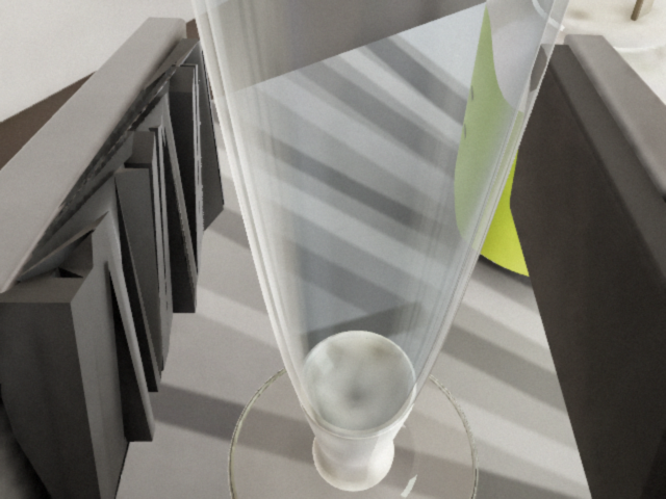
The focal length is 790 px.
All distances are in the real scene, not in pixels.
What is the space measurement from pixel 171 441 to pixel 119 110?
14.3 cm

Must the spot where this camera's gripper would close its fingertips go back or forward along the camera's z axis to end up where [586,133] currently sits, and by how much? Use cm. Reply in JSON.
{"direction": "back", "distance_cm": 2.4}

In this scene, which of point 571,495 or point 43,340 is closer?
point 43,340

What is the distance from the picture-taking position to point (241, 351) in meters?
0.208

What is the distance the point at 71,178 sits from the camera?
5.2 centimetres

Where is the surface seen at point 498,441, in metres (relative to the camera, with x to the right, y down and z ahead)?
(0.040, 0.047, 0.192)

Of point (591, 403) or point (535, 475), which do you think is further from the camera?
point (535, 475)

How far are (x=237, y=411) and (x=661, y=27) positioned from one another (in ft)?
0.434

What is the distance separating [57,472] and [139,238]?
17 millimetres

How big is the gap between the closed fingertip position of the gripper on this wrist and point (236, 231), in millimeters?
155

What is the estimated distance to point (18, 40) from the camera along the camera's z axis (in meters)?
0.271

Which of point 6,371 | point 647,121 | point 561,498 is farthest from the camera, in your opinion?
point 561,498

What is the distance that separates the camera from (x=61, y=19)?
0.280 meters

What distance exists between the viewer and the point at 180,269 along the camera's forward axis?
0.070 metres

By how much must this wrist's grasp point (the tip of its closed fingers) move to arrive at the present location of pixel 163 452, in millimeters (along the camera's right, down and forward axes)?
(-44, 62, 103)

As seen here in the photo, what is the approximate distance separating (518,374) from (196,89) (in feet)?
0.504

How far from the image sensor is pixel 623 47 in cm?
17.1

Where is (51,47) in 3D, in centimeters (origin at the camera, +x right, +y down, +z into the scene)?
(-10.0, -7.2, 28.2)

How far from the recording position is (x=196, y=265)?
75 mm

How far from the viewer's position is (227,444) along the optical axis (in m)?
0.190

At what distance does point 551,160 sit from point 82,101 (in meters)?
0.040

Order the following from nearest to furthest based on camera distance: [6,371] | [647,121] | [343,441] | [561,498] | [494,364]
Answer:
[6,371], [647,121], [343,441], [561,498], [494,364]

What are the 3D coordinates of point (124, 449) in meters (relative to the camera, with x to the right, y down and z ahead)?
(-0.015, 0.015, 0.057)

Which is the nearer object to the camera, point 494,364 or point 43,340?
point 43,340

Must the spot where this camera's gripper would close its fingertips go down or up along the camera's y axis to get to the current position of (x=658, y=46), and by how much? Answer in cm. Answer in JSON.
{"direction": "up", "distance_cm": 3.1}

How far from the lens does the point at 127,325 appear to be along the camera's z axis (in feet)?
0.175
